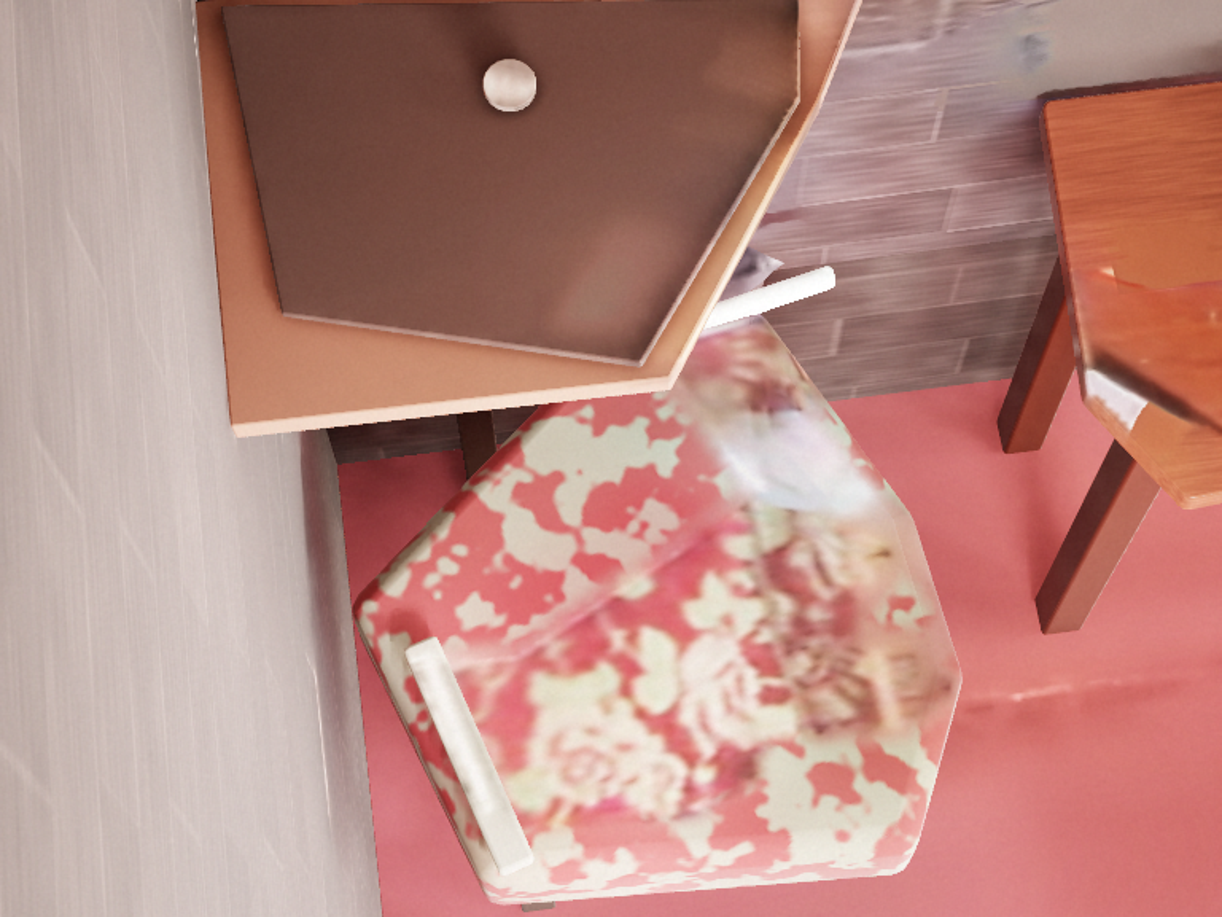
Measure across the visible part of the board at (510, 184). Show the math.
Real size ≈ 39.9 cm
Edges: (256, 188), (750, 182)
Size in the image = √((750 − 256)² + (188 − 182)²) = 494 px
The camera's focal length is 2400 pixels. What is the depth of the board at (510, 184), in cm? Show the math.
Distance = focal length × real size / size in the image = 2400 × 39.9 / 494 = 193.8 cm
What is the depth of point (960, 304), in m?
2.825
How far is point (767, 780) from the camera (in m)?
2.273
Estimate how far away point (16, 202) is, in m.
1.107
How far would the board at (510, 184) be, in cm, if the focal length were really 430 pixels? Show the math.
Distance = focal length × real size / size in the image = 430 × 39.9 / 494 = 34.7 cm
